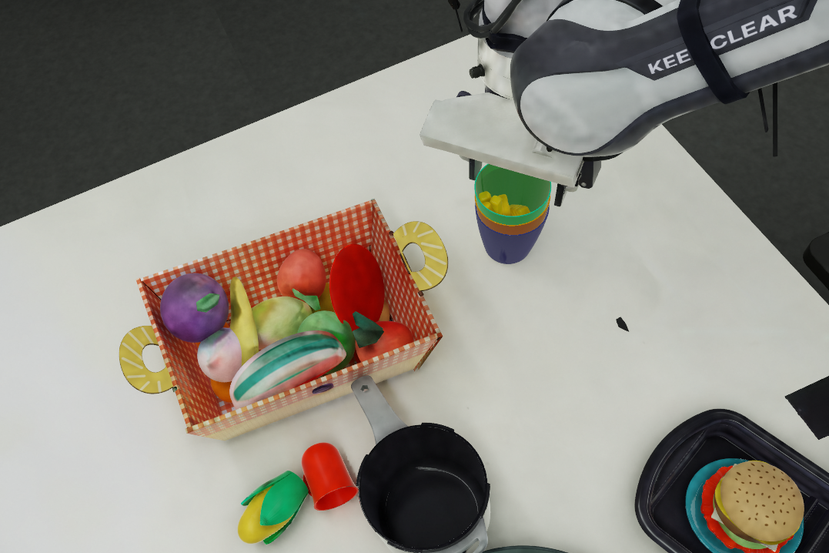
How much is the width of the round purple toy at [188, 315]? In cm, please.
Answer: ~6.9cm
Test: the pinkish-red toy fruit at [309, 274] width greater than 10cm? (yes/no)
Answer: no
